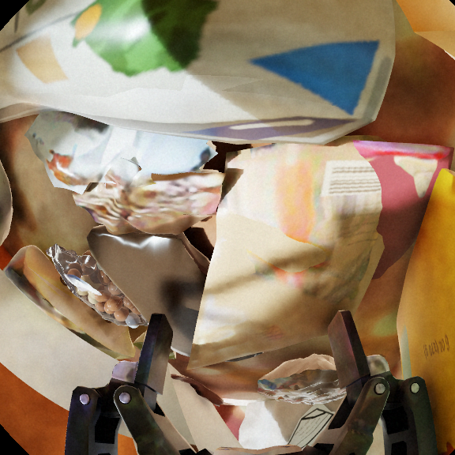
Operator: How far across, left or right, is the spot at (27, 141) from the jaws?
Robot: 12.3 centimeters to the left.
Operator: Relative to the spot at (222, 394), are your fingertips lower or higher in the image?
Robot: In the image, the fingertips appear higher than the spot at (222, 394).
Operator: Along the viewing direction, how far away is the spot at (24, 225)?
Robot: Its depth is about 10.3 centimeters.
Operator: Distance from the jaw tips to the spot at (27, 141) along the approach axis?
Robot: 1.8 centimeters in the pointing direction.
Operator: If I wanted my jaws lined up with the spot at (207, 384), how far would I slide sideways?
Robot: Estimate: 5.0 centimeters to the left.
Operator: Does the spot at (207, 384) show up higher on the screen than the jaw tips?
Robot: No.
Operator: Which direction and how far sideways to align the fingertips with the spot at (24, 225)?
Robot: It comes to 16.9 centimeters to the left.
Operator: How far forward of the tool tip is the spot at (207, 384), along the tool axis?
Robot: That'd be 0.5 centimeters.
